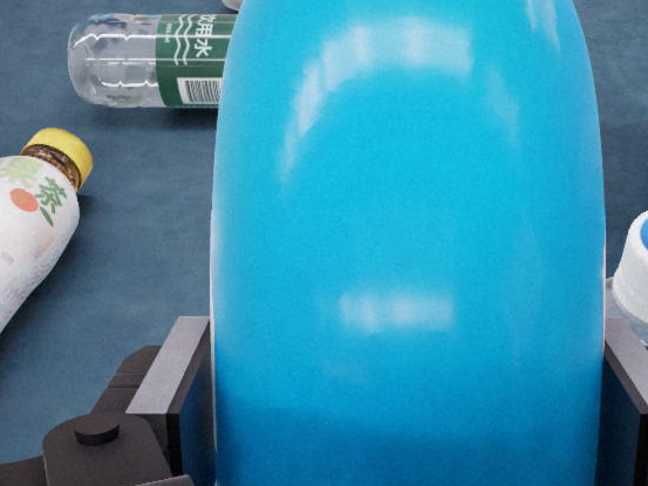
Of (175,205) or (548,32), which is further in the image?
(175,205)

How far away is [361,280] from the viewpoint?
0.11 m

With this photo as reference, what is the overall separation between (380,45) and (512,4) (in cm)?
2.0

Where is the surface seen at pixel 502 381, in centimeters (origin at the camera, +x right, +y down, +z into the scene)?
(2.1, 1.7, 10.9)

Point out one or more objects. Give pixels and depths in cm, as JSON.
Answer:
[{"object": "clear bottle", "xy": [171, 43], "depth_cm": 62.9}]

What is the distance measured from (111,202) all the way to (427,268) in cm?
51.5

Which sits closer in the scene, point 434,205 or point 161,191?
point 434,205

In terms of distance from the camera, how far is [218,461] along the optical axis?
0.13 m

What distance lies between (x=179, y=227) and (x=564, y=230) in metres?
0.48

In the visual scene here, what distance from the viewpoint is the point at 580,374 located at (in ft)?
0.38

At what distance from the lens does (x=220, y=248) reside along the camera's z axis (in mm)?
126

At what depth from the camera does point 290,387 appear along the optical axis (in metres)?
0.11

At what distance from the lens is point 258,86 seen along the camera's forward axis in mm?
123

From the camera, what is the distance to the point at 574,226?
116 mm

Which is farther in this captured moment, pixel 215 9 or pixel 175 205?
pixel 215 9

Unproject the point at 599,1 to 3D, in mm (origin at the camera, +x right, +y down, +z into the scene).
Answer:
(231, -203, 766)

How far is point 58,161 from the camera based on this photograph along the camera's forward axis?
0.56 meters

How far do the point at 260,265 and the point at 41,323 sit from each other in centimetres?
43.5
